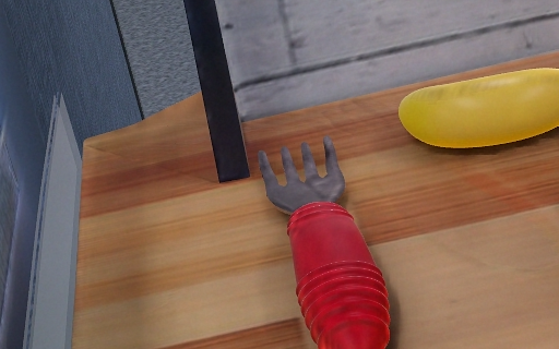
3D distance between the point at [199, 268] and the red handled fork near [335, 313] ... 7.6 cm
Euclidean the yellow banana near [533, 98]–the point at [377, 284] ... 10.7 cm
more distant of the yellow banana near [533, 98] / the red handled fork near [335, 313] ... the yellow banana
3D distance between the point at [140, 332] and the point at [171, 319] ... 1.0 cm
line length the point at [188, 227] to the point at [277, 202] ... 3.0 cm
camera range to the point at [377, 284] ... 40.6 cm
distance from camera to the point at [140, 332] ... 43.6 cm
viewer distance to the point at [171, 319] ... 43.9 cm
